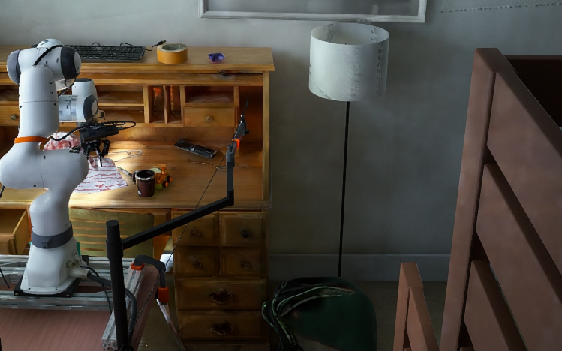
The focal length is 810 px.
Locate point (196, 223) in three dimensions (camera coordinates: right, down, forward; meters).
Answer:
(-0.311, 0.179, 3.009)

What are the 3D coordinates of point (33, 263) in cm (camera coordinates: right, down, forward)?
(-73.0, 26.0, 240.8)

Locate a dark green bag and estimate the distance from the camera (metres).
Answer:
(313, 319), 3.021 metres

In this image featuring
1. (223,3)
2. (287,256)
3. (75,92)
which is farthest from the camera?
(287,256)

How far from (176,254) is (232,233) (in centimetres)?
24.5

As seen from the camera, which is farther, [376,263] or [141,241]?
[376,263]

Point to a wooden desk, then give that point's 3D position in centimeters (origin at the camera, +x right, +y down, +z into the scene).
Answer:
[144, 78], at (-52.2, -37.1, 309.4)

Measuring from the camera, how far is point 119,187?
3.078 m

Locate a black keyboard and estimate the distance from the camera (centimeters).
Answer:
[87, 52], 314.2 centimeters

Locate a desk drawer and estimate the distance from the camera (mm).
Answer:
(230, 301), 3193 mm

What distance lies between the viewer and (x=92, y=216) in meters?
2.851

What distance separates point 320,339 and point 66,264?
107.2cm

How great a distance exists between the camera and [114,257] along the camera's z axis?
6.850ft

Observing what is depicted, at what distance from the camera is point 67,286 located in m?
2.418

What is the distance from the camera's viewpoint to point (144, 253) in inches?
117.98

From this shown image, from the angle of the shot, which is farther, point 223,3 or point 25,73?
point 223,3

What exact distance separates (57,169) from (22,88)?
254mm

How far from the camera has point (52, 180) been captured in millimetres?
2346

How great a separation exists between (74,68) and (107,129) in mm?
512

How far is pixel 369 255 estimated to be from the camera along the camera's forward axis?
3774mm

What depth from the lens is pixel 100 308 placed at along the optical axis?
2408 millimetres
